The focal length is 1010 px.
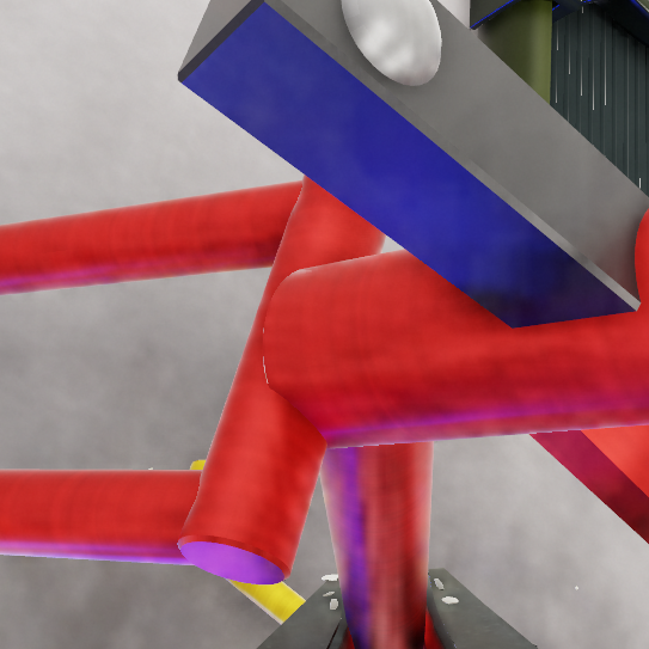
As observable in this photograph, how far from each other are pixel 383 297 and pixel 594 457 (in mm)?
17

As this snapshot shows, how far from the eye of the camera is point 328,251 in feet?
0.22

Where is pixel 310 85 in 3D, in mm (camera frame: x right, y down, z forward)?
(-1, -10, 42)

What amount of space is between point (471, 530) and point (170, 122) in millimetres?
106

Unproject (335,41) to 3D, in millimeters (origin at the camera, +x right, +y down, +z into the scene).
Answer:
(0, -11, 41)

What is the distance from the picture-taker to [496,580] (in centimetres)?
21.8

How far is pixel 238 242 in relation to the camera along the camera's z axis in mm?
75

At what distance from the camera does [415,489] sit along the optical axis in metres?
0.07

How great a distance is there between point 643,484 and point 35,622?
12.9cm

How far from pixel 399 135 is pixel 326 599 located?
0.278 ft

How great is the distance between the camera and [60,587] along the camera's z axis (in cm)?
16.9

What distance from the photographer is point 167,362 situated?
0.19 metres

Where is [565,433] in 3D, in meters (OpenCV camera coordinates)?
(0.014, 0.006, 0.059)

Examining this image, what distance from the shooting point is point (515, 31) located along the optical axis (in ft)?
0.83

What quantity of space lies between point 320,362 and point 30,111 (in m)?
0.15

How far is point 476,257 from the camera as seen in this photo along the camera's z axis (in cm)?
4.9

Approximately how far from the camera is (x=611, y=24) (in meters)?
0.29
